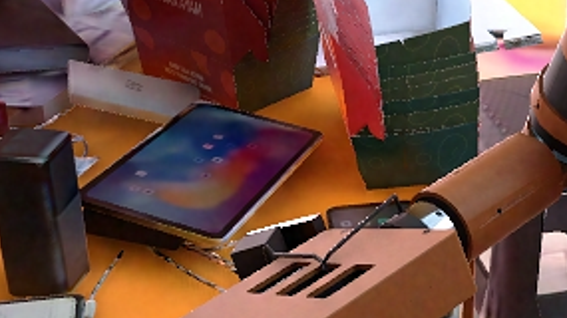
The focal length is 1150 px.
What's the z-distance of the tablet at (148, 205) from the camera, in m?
0.994 metres
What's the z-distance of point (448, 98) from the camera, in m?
1.044 metres
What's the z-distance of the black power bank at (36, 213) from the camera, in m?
0.921 metres
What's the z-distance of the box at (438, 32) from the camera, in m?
1.016 metres
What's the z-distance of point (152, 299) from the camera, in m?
0.954 metres
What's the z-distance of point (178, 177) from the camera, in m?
1.042 metres
